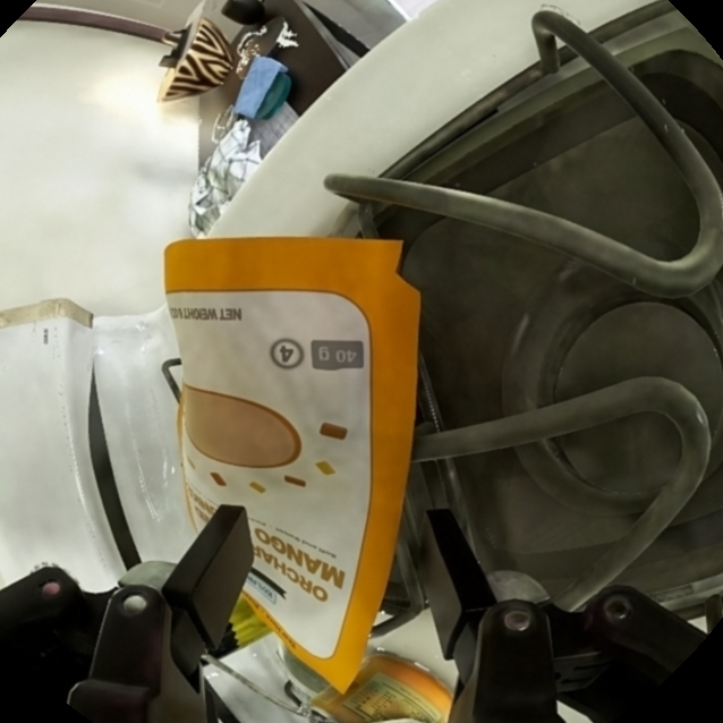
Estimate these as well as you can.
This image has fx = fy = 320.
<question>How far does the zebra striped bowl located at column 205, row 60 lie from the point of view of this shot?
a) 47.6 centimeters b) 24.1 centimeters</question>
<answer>a) 47.6 centimeters</answer>
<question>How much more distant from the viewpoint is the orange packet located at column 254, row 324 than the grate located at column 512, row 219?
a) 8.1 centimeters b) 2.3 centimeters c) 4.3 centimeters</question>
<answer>b) 2.3 centimeters</answer>
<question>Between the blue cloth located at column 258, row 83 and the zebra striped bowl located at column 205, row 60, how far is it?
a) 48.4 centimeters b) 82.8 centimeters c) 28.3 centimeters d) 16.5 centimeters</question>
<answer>c) 28.3 centimeters</answer>
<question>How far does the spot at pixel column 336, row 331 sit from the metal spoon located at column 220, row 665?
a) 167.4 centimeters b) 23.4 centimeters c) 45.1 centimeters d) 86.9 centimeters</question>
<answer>b) 23.4 centimeters</answer>
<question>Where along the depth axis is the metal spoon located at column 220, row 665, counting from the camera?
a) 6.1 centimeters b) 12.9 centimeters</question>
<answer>b) 12.9 centimeters</answer>
